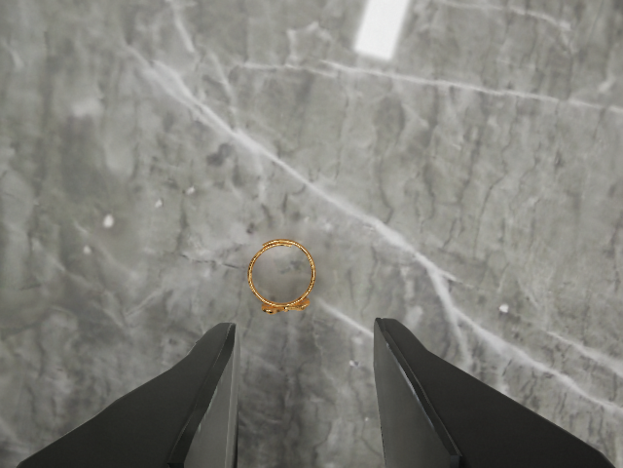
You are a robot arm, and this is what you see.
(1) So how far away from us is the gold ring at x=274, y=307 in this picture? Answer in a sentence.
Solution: In this image, the depth of the gold ring at x=274, y=307 is roughly 24.5 cm.
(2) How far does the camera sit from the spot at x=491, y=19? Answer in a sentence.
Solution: The range from the camera to the spot at x=491, y=19 is 23.2 cm.
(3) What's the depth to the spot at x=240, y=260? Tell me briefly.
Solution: The spot at x=240, y=260 is at a depth of 24.6 cm.
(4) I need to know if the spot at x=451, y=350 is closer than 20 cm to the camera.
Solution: nope
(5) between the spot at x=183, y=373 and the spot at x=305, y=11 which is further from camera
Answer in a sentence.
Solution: Checking the spot at x=183, y=373 against the spot at x=305, y=11, the farther from the camera turns out to be the spot at x=305, y=11.
